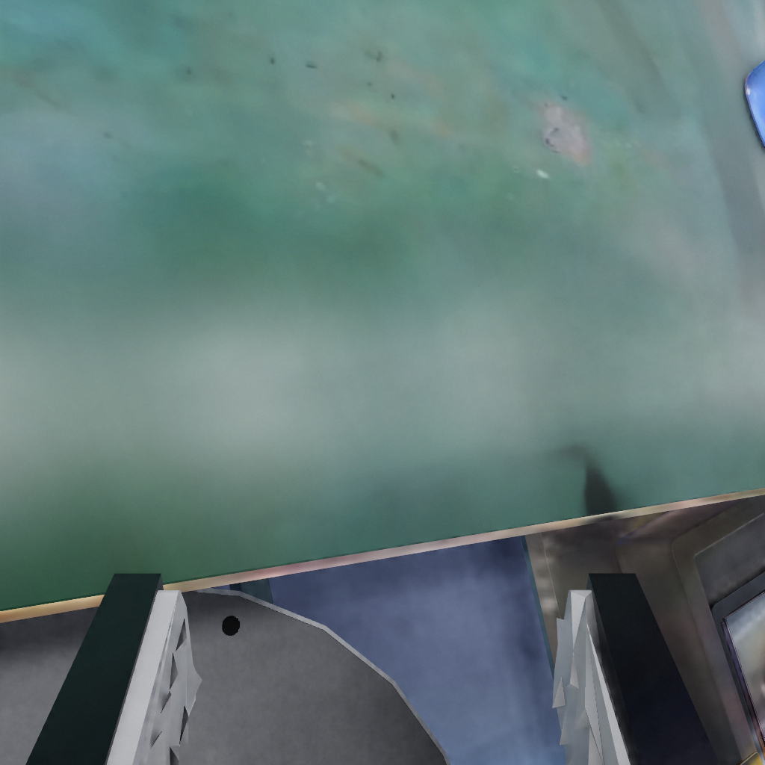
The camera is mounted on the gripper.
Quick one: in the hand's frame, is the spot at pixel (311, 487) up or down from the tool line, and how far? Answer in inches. Down: 1.8in
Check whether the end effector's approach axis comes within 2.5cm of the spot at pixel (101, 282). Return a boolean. False
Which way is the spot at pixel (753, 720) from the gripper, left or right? Right
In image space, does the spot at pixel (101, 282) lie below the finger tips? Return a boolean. False
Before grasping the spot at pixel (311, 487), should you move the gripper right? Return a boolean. False
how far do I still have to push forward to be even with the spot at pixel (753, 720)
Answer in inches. 9.3in
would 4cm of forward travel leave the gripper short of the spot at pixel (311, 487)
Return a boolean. True
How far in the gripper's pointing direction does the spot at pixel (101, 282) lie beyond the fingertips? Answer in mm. 90mm
